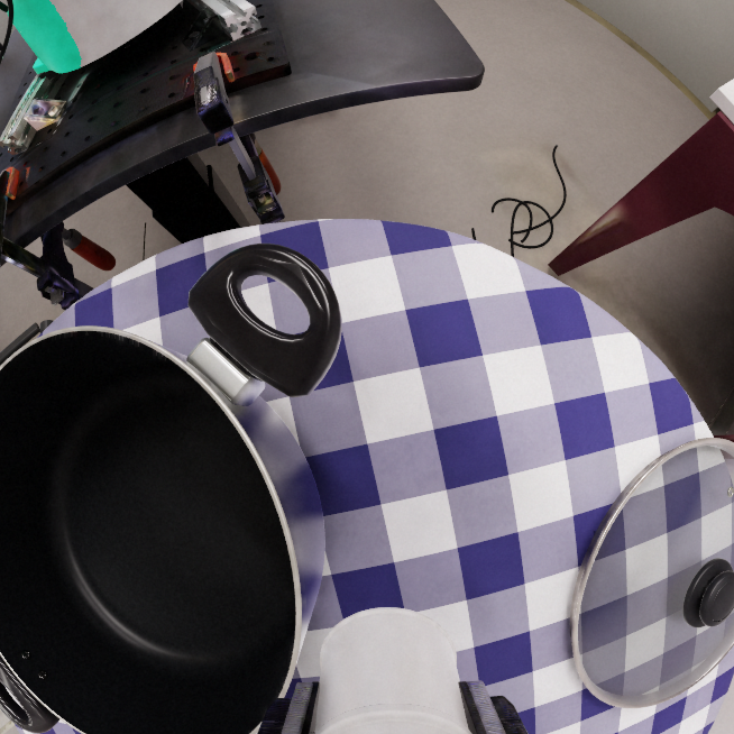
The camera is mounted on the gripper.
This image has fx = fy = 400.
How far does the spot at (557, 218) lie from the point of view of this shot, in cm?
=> approx. 112.9 centimeters
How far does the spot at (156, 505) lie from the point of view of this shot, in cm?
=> approx. 24.3 centimeters
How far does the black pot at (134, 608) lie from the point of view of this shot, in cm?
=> approx. 23.0 centimeters
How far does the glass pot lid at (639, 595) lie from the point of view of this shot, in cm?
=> approx. 20.0 centimeters
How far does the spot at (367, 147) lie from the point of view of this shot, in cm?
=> approx. 118.2 centimeters
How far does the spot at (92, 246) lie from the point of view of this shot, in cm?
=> approx. 35.4 centimeters
